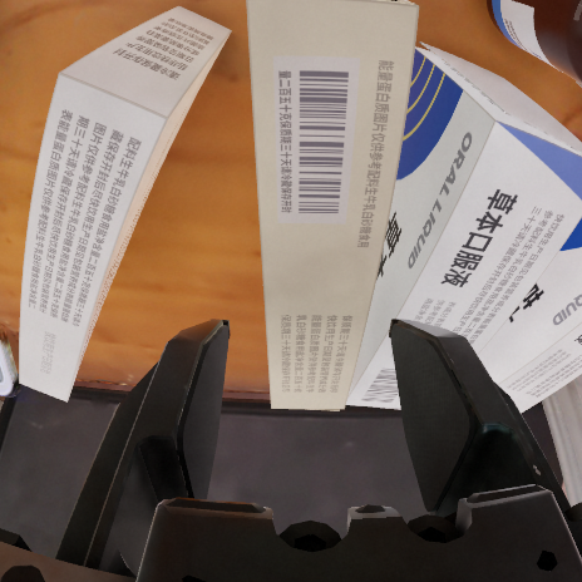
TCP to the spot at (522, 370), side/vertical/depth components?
Right by 4.2 in, down by 2.0 in and forward by 1.7 in.
